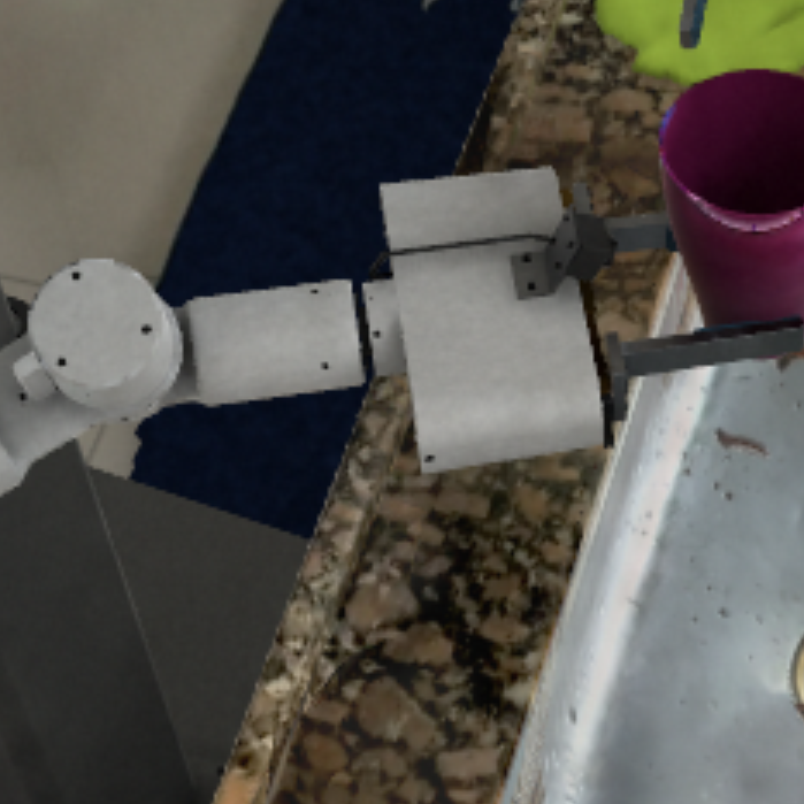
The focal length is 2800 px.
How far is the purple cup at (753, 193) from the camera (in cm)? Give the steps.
Physical size ≈ 12.2 cm
Endpoints: (740, 323), (766, 69)
Apparent size = √((766 − 740)² + (323 − 69)²) = 255 px
Distance from the camera = focal length × physical size ÷ apparent size = 2800 × 12.2 ÷ 255 = 134.0 cm
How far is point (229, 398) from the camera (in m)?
1.344
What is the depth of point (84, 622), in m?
1.713
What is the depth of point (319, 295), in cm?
134.1
